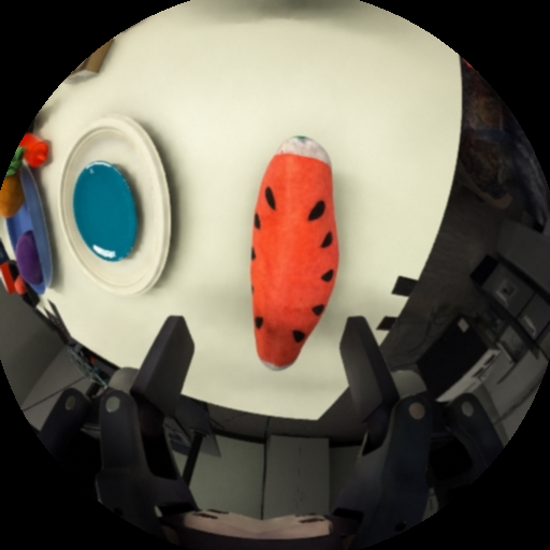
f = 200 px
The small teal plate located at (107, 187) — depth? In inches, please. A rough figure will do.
Around 5 inches.
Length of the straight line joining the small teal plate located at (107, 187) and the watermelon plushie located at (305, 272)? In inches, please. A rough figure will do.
It's about 7 inches.
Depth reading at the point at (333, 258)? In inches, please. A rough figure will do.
The point at (333, 258) sits about 4 inches away.
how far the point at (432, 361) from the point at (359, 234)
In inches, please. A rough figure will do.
Estimated: 70 inches.
